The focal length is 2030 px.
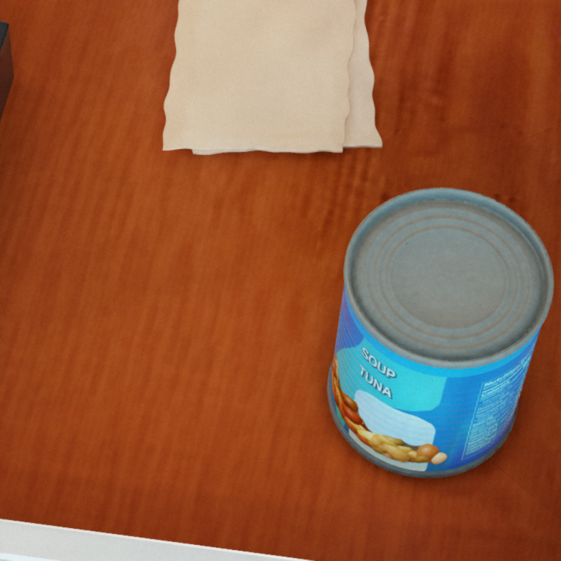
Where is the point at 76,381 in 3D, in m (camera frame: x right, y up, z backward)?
(-0.071, -0.035, -0.708)

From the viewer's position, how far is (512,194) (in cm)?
76.0

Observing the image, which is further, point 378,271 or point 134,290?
point 134,290

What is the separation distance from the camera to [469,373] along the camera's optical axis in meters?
0.636

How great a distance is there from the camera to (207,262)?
0.737 meters

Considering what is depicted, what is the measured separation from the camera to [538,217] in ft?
2.476

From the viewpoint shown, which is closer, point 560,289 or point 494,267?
point 494,267

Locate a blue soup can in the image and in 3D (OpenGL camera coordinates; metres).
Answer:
(471, 428), at (0.063, -0.049, -0.670)

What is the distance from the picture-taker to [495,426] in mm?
681

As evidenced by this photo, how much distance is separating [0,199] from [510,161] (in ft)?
0.628

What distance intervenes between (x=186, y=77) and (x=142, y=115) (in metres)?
0.023

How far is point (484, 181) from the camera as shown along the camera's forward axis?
76.2 cm

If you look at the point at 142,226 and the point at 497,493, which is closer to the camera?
the point at 497,493

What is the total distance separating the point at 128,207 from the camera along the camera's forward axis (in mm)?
748

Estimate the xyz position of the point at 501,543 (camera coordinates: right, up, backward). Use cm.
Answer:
(7.4, -8.8, -68.4)

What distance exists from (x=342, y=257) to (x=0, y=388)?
13.3cm

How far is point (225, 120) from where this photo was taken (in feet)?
2.511

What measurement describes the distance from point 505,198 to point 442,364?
0.146m
